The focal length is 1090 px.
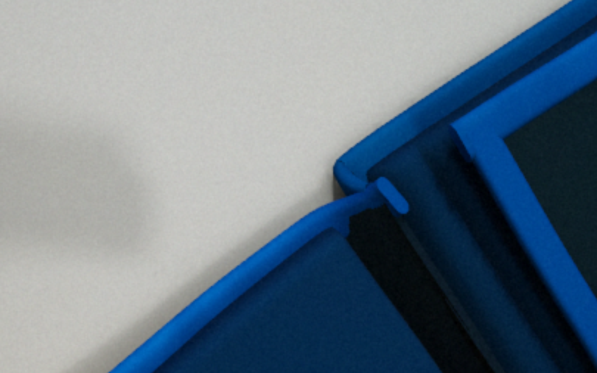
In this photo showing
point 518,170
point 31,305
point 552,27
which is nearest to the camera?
point 31,305

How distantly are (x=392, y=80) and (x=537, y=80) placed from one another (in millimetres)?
43

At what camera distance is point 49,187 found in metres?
0.285

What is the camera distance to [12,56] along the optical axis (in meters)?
0.285

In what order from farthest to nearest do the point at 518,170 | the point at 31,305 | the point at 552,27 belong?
the point at 552,27
the point at 518,170
the point at 31,305

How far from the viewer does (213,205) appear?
11.85 inches

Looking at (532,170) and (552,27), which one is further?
(552,27)

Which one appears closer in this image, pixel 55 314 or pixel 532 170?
pixel 55 314

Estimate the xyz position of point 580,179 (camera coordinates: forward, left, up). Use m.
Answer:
(0.314, -0.082, 0.002)

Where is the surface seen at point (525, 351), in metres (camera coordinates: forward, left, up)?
(0.320, -0.067, -0.049)

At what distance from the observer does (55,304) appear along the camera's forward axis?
28.2 centimetres

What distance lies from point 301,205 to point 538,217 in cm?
6.7

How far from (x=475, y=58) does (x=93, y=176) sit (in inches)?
4.94

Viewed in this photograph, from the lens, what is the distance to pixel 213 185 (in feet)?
0.990

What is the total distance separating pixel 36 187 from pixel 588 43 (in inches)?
6.38

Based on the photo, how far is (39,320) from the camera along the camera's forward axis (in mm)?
280

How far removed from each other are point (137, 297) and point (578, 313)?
125 mm

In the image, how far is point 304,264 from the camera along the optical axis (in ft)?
0.945

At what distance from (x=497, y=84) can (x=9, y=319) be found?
6.14 inches

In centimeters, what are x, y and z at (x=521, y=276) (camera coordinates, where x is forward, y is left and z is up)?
(31.9, -6.6, -2.6)

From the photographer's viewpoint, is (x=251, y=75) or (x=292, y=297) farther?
(x=251, y=75)

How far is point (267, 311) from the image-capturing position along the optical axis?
0.922 ft

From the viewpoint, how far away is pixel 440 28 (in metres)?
0.335
